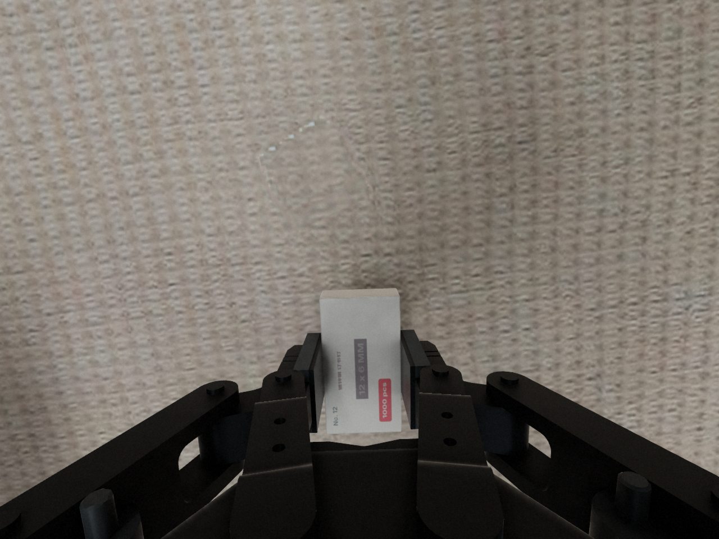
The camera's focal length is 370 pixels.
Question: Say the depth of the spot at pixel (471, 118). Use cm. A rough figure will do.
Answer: 18

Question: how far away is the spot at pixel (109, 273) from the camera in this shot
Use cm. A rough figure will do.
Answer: 20

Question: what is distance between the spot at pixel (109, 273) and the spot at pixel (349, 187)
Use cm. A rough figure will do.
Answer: 13

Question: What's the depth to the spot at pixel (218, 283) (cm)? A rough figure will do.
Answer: 20

